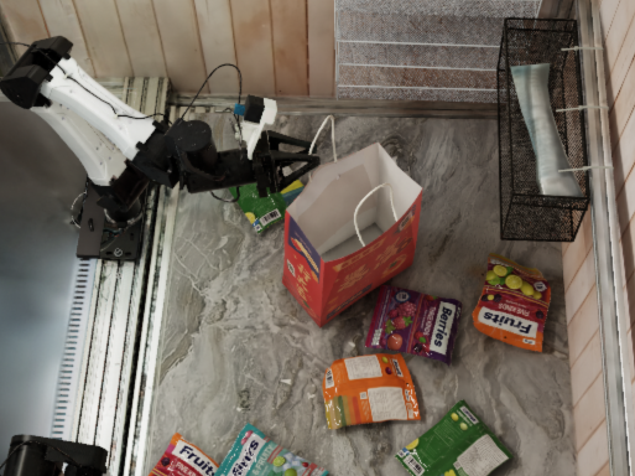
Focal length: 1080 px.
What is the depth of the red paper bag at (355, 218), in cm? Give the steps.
Real size ~ 32.0 cm
Edges: (315, 322), (383, 148)
Size in pixels = sqrt((383 - 315)**2 + (322 - 148)**2) = 187 px
Distance from the camera = focal length * real size / size in pixels = 1080 * 32.0 / 187 = 184.8 cm
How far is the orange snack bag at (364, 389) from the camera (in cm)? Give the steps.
Real size ~ 15.3 cm
Edges: (323, 394), (413, 385)
Size in pixels = sqrt((413 - 323)**2 + (394 - 385)**2) = 90 px
Distance from the camera = focal length * real size / size in pixels = 1080 * 15.3 / 90 = 183.6 cm
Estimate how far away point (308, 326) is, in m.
1.895
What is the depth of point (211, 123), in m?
2.107
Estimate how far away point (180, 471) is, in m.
1.749
